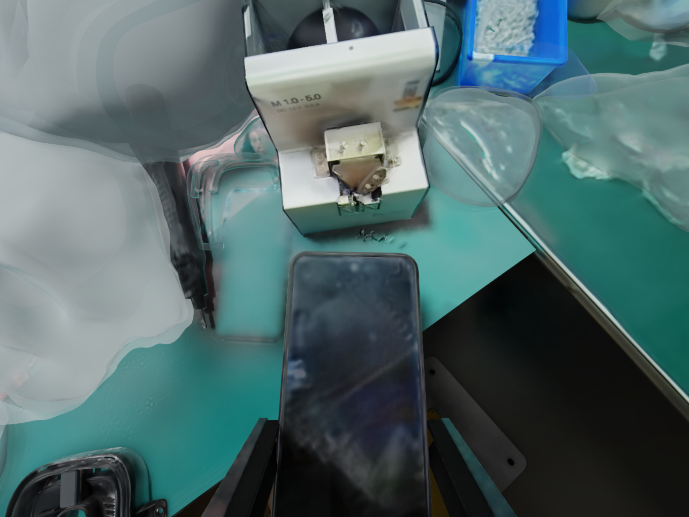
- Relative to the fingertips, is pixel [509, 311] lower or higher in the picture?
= higher
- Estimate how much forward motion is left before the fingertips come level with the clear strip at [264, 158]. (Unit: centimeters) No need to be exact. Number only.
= 15
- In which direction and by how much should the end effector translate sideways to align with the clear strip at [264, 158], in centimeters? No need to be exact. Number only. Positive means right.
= -10
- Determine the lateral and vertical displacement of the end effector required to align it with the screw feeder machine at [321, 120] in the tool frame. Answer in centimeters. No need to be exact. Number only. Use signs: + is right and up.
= -2, 20
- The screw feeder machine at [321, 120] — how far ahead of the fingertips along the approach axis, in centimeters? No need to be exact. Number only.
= 6
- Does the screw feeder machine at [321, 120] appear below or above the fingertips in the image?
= above
